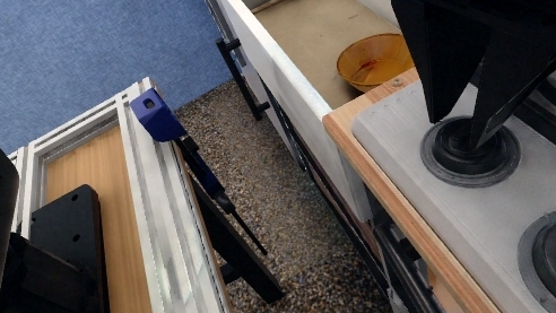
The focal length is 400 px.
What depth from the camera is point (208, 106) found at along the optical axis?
1.173 m

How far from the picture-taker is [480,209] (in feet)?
0.726

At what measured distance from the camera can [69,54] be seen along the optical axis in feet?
3.017

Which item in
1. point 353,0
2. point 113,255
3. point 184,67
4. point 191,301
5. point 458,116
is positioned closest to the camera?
point 191,301

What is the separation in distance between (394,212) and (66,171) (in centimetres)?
29.2

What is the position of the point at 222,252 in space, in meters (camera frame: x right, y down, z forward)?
(-0.085, 0.142, 0.601)

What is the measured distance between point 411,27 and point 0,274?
21.7 cm

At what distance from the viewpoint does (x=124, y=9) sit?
2.961ft

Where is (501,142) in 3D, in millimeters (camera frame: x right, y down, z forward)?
(117, -8, 228)

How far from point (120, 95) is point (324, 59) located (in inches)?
9.53

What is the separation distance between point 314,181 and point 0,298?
72.9cm

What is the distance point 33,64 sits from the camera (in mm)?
900

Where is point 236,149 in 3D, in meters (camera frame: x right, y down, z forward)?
(-0.110, -0.019, 1.040)

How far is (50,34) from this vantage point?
86.9 cm

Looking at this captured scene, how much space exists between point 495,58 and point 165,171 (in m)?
0.226

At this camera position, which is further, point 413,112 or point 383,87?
point 383,87

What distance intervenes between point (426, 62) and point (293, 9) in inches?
16.00

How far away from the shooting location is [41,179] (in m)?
0.354

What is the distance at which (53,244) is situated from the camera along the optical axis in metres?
0.288

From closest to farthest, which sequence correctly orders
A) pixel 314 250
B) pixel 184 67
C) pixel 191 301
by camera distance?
pixel 191 301
pixel 314 250
pixel 184 67

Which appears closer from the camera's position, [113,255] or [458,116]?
[458,116]

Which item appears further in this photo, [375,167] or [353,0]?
[353,0]

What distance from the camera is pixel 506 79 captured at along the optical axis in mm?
166
